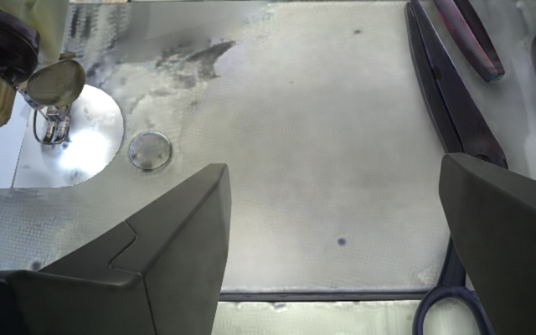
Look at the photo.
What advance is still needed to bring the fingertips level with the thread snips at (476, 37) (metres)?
Approximately 0.186 metres
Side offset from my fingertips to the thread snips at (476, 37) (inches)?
Right 3.9 inches
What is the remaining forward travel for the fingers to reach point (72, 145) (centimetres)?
Approximately 14.2 centimetres
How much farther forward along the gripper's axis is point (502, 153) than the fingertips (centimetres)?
Approximately 13.0 centimetres
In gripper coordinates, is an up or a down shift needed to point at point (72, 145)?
Down
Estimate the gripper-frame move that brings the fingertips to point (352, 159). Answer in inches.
Right 1.1 inches, down 2.4 inches, forward 5.4 inches
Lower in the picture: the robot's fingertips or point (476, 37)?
The robot's fingertips
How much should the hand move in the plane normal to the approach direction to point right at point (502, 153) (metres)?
Right 0.102 metres, down 0.054 metres
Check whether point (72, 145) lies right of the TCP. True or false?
False
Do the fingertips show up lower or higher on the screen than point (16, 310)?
Higher
